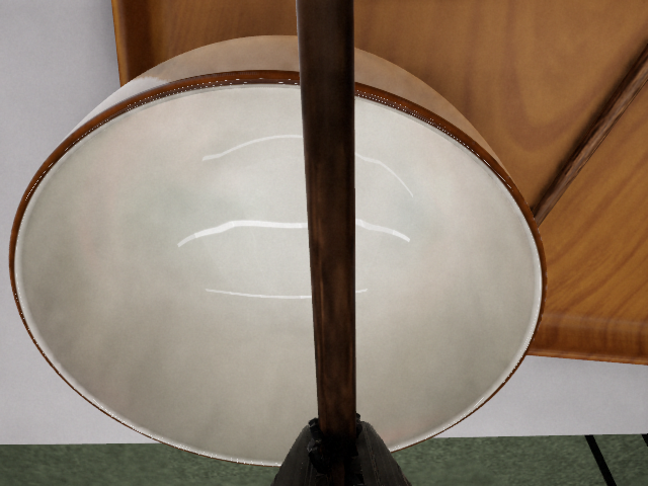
Of the surface at column 286, row 429 and the surface at column 318, row 294, the more distant from the viewpoint is the surface at column 286, row 429.
Of the brown wooden chopstick at column 331, row 227 and the surface at column 478, row 109, the more distant from the viewpoint is the surface at column 478, row 109.
Of the surface at column 268, row 184 and the surface at column 44, row 212, the more distant from the viewpoint is the surface at column 268, row 184.
